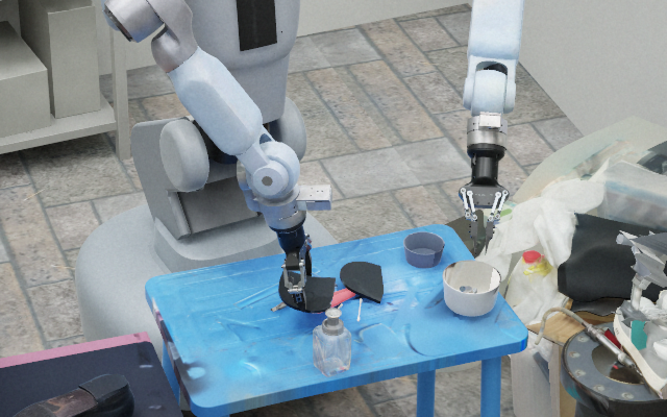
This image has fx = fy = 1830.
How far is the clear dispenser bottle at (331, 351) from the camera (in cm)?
323.8
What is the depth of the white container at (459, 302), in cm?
330.1
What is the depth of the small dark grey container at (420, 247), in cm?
356.4
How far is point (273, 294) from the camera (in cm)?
344.1
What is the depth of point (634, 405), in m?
3.352
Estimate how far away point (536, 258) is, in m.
3.999
